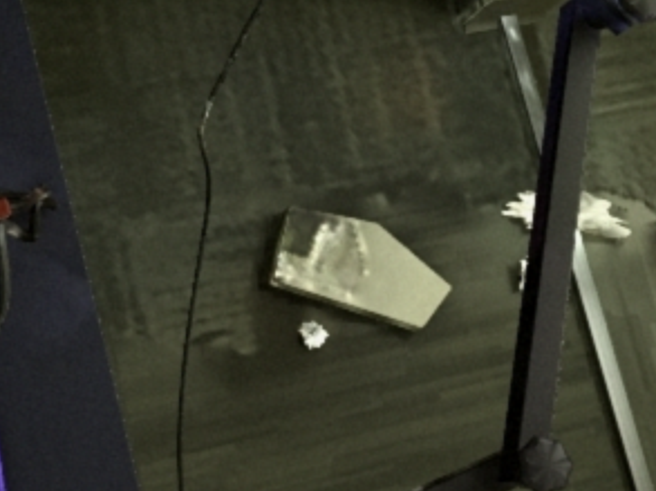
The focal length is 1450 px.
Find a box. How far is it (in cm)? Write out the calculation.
Position in the image: (334, 254)
Edge pixels: (277, 239), (447, 294)
Size in the image = √((447 - 277)² + (294 - 239)²) = 179 px
True size ≈ 21.8 cm
Distance from the camera = focal length × true size / size in the image = 1450 × 21.8 / 179 = 176.6 cm
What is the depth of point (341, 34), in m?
1.828
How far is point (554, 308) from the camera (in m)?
0.817
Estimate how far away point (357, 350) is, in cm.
171.9
